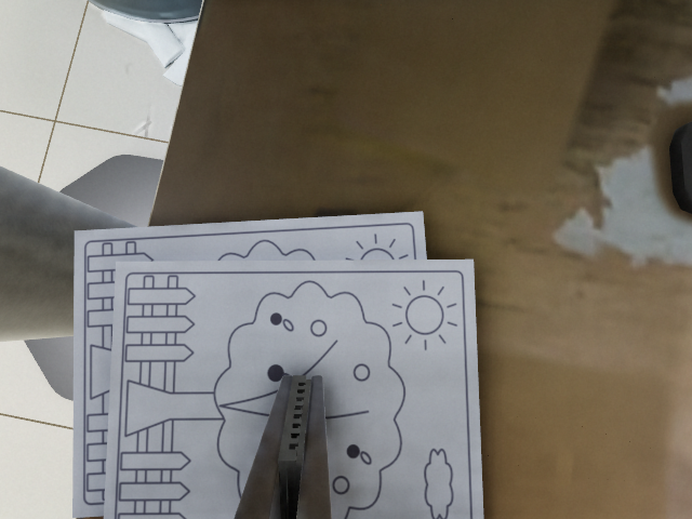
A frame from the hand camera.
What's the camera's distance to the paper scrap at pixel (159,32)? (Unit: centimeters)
104.3
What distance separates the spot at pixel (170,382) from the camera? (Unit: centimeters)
15.3
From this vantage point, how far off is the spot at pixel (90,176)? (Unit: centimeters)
96.9
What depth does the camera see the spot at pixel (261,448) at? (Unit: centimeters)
11.1
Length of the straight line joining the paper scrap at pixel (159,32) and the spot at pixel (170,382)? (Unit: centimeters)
110.1
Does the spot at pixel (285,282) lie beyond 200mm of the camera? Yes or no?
No.
